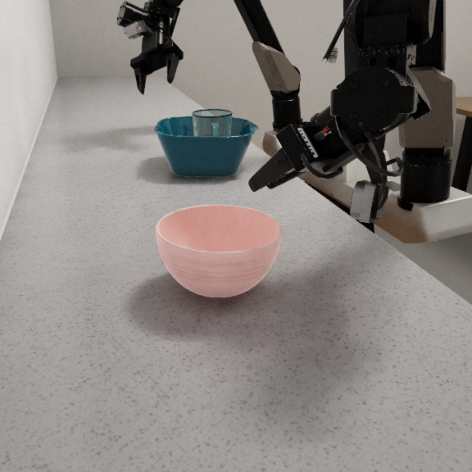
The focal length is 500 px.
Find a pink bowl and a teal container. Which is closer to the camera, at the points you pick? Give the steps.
Pink bowl: pixel (198, 241), depth ≈ 64.8 cm
Teal container: pixel (226, 156), depth ≈ 99.8 cm
Compare the depths: 64.8 < 99.8
Closer to the camera: pink bowl
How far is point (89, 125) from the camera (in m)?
1.500
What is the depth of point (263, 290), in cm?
60.5
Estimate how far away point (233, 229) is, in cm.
65.0
